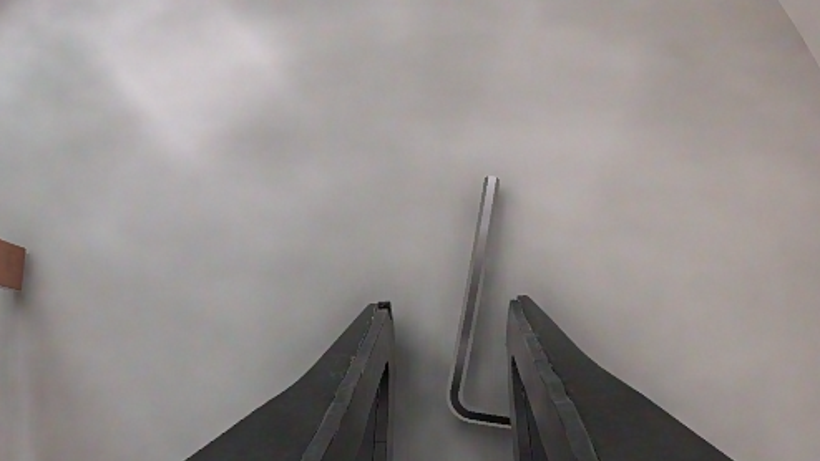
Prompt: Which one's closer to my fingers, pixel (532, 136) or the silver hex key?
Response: The silver hex key

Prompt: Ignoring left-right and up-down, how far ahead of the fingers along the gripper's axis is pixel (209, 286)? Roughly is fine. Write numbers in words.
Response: One centimetre

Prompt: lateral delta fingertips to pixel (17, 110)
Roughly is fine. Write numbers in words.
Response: Left by twenty-two centimetres

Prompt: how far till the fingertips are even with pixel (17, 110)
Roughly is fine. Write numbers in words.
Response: Seven centimetres

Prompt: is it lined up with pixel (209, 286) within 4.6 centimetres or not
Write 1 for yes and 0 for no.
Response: 0

